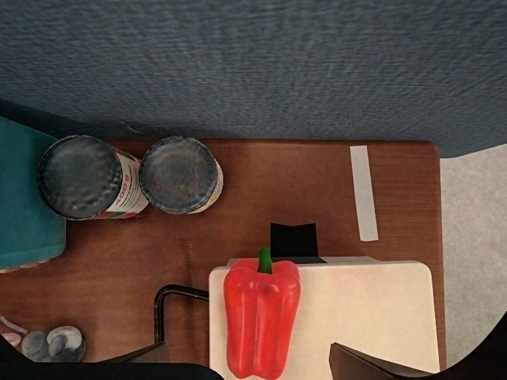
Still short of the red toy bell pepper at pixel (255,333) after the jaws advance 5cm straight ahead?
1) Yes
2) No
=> 2
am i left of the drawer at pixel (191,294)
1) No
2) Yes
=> 1
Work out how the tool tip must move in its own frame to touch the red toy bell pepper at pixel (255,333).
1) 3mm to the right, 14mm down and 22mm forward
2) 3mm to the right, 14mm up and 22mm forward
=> 1
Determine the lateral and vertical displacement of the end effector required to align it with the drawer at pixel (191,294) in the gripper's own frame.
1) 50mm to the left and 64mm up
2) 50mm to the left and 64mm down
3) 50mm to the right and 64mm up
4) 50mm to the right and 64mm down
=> 2
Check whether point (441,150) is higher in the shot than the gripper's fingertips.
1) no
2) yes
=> 2
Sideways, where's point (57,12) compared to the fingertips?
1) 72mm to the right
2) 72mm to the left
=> 2
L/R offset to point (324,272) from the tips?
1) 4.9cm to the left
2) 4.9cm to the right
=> 2
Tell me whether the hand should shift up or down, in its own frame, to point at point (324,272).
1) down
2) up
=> 1
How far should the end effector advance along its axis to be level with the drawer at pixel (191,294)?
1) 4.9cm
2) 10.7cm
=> 2
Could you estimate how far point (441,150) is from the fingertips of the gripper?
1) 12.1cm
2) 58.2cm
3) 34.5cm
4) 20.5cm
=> 3
